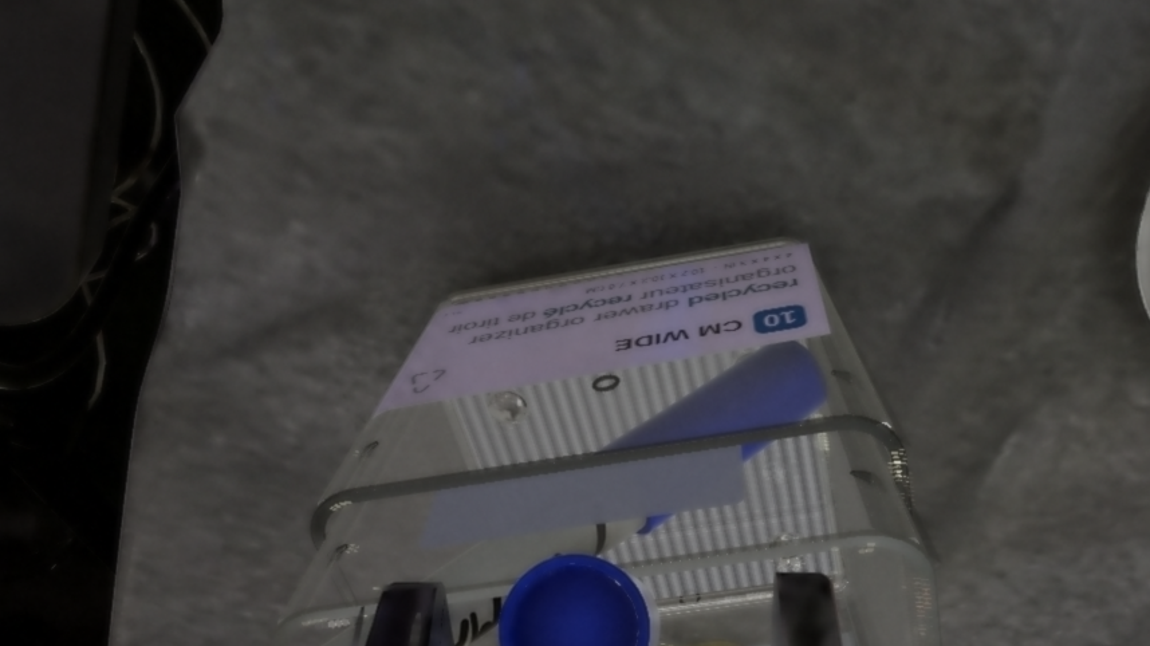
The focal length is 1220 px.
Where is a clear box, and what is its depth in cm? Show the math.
Pixel: (638, 338)
Endpoints: (375, 408), (869, 367)
Span in pixels = sqrt((869 - 375)^2 + (408 - 367)^2) = 496 px
True span: about 8.9 cm
Distance from the camera = focal length * true span / span in pixels = 1220 * 8.9 / 496 = 21.9 cm
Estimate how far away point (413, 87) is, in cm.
23.7
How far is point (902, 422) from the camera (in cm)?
28.9
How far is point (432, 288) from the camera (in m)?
0.265
